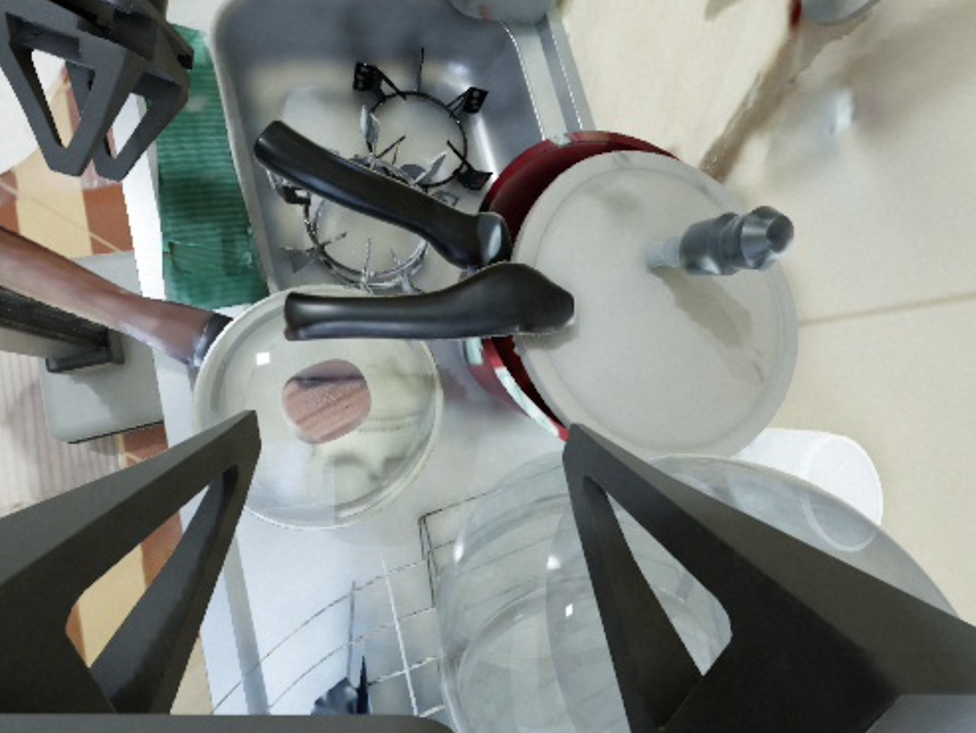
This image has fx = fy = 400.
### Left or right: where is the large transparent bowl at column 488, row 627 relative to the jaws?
Right.

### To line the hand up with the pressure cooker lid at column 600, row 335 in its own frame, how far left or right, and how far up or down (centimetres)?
Right by 12.6 cm; down by 5.4 cm.

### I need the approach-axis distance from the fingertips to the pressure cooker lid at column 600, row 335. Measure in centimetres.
15.7 cm.

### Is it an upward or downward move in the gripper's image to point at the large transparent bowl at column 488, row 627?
Down.

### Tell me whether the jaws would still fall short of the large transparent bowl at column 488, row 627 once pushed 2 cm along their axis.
Yes.

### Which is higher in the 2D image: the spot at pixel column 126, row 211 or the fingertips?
The spot at pixel column 126, row 211.

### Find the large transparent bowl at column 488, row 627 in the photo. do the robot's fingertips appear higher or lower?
Higher.

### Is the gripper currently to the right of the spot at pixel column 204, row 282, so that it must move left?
Yes.

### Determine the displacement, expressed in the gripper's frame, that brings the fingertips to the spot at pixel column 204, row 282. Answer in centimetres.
Left by 20.4 cm; down by 5.4 cm; forward by 27.2 cm.

